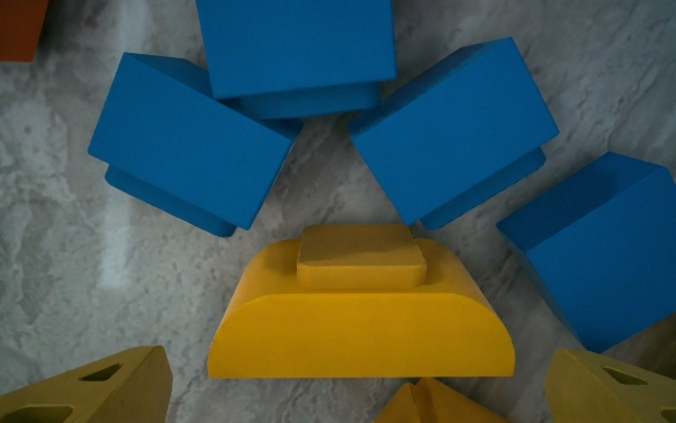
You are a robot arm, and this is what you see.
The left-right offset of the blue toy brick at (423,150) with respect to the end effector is 1 centimeter right.
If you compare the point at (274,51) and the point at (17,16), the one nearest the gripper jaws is the point at (274,51).
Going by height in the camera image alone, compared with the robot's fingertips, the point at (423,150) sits higher.
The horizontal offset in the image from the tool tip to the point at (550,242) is 4 centimeters right.
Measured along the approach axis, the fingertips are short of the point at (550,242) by 1 centimeter.
